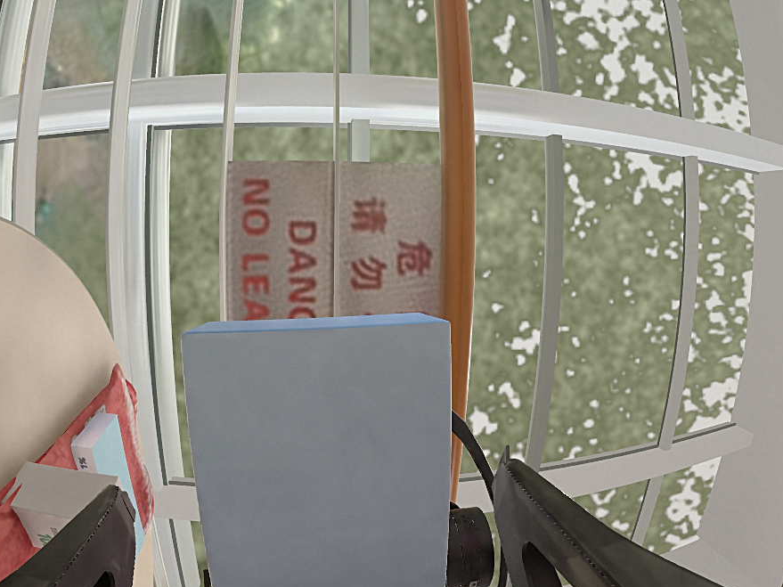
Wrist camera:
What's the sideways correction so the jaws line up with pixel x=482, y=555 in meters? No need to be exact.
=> Lining my fingers up with pixel x=482, y=555 takes a sideways move of 0.10m right.
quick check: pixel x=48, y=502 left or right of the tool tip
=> Relative to my fingers, pixel x=48, y=502 is on my left.
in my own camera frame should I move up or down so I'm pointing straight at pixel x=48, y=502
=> Per the wrist feed, pointing the jaws at pixel x=48, y=502 needs a move down.
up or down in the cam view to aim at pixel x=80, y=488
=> For pointing at pixel x=80, y=488, the required shift in the wrist image is down.
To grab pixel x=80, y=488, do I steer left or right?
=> Compared with the jaws, pixel x=80, y=488 is off to the left.
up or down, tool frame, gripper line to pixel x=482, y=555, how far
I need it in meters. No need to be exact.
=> In the wrist camera image, the vertical offset of pixel x=482, y=555 from the gripper's pointing line is 0.16m down.
